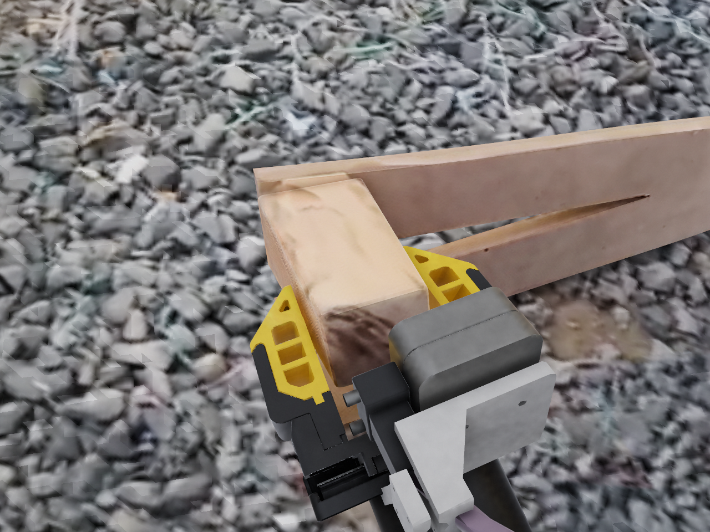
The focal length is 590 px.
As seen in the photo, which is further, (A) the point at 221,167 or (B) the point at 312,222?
(A) the point at 221,167

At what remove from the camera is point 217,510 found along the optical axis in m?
0.363

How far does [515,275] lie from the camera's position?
400 millimetres

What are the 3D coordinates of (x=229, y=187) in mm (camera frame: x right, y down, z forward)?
(-97, -61, 452)

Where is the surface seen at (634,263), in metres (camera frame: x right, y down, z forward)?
(0.208, -0.002, 0.437)

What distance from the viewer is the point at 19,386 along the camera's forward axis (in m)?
0.385

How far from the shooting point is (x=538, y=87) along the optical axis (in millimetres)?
496

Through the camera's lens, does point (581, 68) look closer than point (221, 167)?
No

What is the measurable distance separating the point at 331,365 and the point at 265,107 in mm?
296

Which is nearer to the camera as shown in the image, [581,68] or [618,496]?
[618,496]

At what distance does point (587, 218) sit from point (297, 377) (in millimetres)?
233

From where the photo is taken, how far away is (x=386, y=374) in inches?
7.06

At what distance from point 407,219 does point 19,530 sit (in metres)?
0.299

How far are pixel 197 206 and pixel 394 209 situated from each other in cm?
17.7

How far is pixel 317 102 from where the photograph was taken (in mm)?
482

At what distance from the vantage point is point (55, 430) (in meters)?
0.377

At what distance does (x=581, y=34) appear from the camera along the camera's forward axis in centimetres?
52.0

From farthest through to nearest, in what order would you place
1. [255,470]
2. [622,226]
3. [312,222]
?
[622,226] > [255,470] > [312,222]

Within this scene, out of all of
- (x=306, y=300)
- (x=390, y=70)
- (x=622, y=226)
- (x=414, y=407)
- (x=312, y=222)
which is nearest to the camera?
(x=414, y=407)

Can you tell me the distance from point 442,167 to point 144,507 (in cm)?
27.3

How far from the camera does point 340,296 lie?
0.784ft

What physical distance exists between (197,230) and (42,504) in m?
0.202

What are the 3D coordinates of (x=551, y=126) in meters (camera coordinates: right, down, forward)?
(0.161, -0.114, 0.481)
